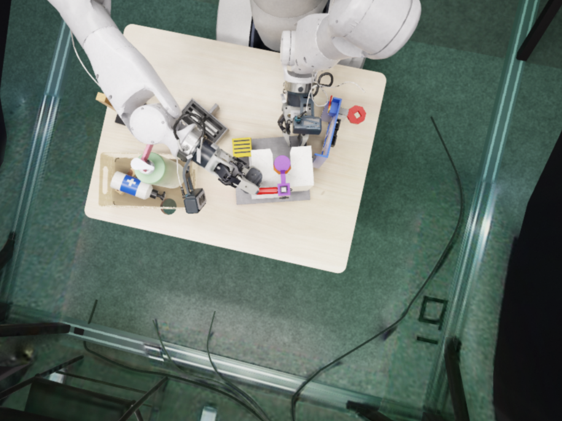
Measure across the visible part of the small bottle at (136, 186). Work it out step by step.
Physical span ≈ 14.9 cm
Edges: (112, 178), (164, 197)
Span in pixels = √((164 - 112)² + (197 - 178)²) = 55 px
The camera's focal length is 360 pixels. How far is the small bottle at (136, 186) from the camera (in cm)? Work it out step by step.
Depth = focal length × physical span / span in pixels = 360 × 14.9 / 55 = 97.5 cm
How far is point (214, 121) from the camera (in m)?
1.053
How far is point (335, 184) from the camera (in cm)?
103.8
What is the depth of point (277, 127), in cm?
104.9
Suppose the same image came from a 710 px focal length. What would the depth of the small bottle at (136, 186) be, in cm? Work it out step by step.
Depth = focal length × physical span / span in pixels = 710 × 14.9 / 55 = 192.3 cm
